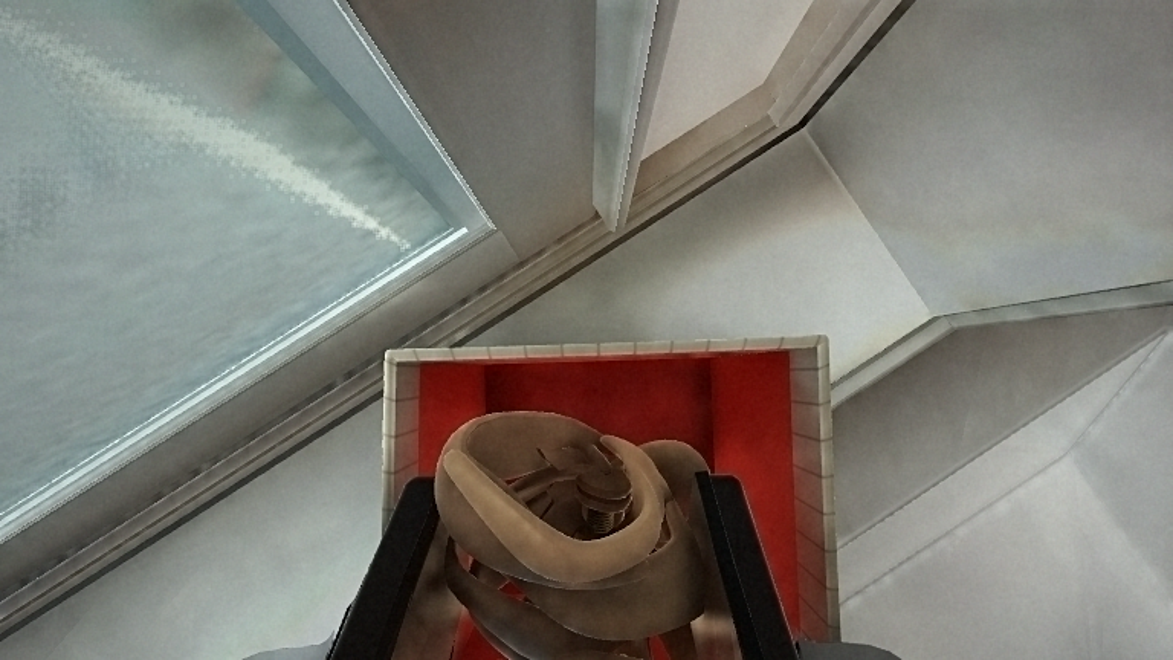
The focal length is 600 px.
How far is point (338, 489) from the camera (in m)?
0.181
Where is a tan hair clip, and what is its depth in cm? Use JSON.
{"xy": [556, 521], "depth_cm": 9.9}
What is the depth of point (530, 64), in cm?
7.8
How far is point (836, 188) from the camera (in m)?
0.186
